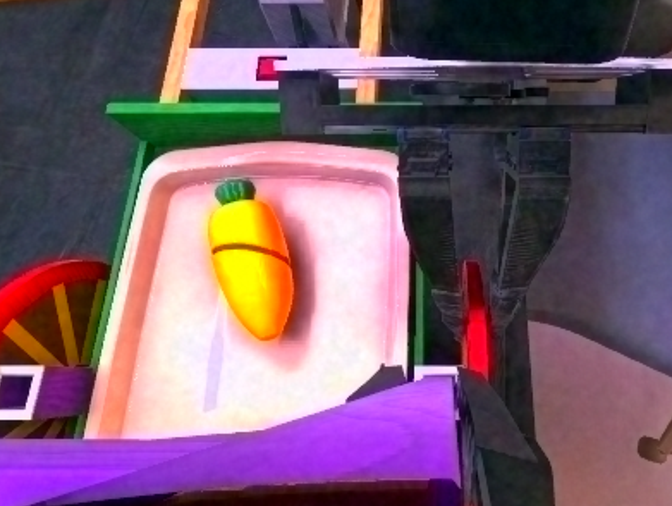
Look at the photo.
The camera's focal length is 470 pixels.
Query: Find the real distance, not the image one, between the orange carrot at pixel [262, 228] and the spot at [495, 441]. Use cm. Tell me briefly.
Result: 16.8 centimetres or so.
Query: How far do you reckon the spot at [253, 260] is from the spot at [315, 357], in cm? Tell me briefly.
Result: It comes to 5.9 centimetres.
Query: What's the distance from my viewpoint to the orange carrot at pixel [262, 228], in cm? Tell me briefly.
Result: 24.4 centimetres.
Query: Give the depth of the spot at [126, 152] relative to the camera. Use cm. Tell me briefly.
Result: Around 44.8 centimetres.
Query: Guess how far the spot at [155, 417] is from the lens. Use cm. Tell me briefly.
Result: The camera is 26.4 centimetres from the spot at [155, 417].
Query: The spot at [315, 357] — depth, in cm? Tell me briefly.
Result: I'd estimate 25.2 centimetres.
Query: depth from camera for the spot at [219, 124]
Use cm. Tell me briefly.
Result: The camera is 27.4 centimetres from the spot at [219, 124].
Query: depth of the spot at [253, 260]
Use cm. Tell me briefly.
Result: Estimated at 23.9 centimetres.
